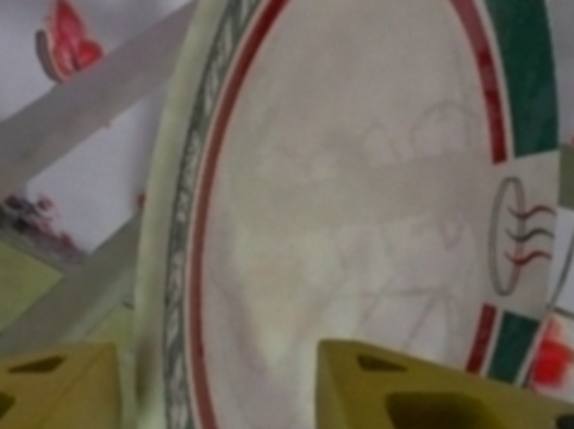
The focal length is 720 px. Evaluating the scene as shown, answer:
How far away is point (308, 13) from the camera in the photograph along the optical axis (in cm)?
15.1

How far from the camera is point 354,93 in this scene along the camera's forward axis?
0.567ft

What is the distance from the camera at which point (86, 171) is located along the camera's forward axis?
697 millimetres

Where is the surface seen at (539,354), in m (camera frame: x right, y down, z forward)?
(0.174, 0.096, 0.504)

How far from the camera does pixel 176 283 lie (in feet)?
0.366

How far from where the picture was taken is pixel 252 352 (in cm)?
14.9

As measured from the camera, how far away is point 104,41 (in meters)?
0.575

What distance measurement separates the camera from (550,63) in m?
0.239

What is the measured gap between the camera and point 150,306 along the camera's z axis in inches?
3.86

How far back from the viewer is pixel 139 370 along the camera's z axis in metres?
0.099
